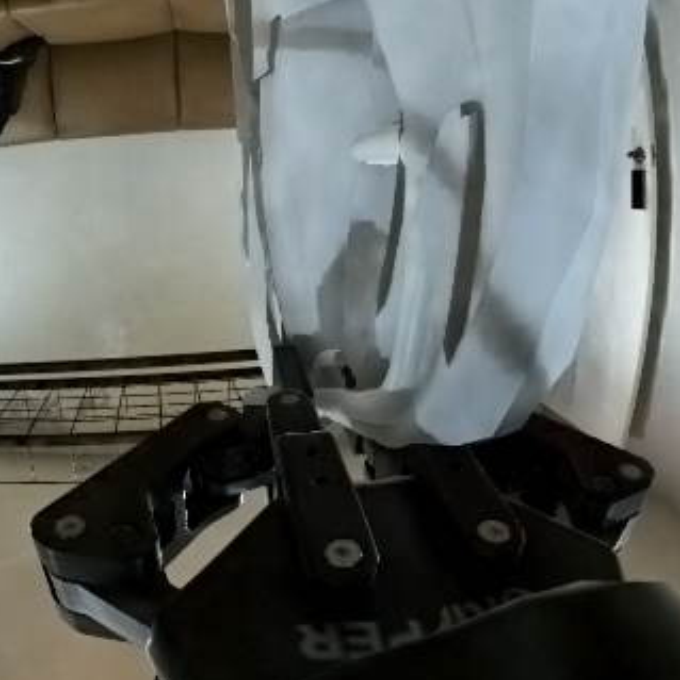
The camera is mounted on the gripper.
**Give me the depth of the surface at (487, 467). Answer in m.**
0.13

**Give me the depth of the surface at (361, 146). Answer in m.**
0.09

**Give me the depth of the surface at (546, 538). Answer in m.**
0.08

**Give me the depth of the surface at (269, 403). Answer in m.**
0.12

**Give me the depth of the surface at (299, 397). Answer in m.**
0.12

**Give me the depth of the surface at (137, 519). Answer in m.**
0.08

